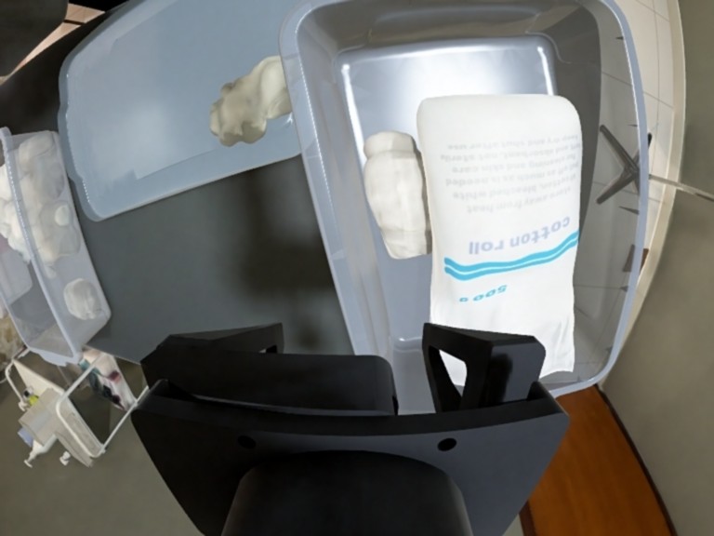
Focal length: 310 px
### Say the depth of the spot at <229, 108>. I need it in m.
0.255 m

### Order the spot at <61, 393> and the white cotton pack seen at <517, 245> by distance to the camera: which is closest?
the white cotton pack seen at <517, 245>

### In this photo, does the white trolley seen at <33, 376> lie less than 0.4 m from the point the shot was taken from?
no

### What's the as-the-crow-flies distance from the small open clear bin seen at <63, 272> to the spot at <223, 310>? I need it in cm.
27.8 cm

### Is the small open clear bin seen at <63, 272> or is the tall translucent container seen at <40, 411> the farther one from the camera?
the tall translucent container

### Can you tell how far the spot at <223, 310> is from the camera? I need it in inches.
15.7 in

